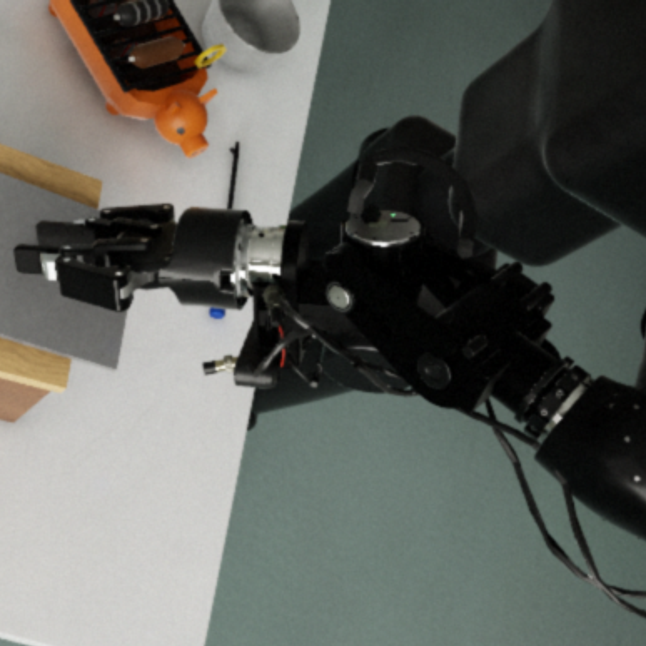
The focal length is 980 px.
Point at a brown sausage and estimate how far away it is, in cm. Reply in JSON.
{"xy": [147, 54], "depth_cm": 100.9}
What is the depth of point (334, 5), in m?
2.45
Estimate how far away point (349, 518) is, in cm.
195.9
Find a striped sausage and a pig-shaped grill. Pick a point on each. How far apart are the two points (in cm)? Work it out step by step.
Striped sausage: pixel (159, 7), depth ≈ 104.0 cm
Pig-shaped grill: pixel (186, 112), depth ≈ 102.8 cm
Gap across the image ≈ 11.7 cm
Depth gap = 104.0 - 102.8 = 1.2 cm
Straight-line distance = sqrt(gap across the image^2 + depth gap^2) = sqrt(11.7^2 + 1.2^2) = 11.8 cm
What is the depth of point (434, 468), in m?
2.12
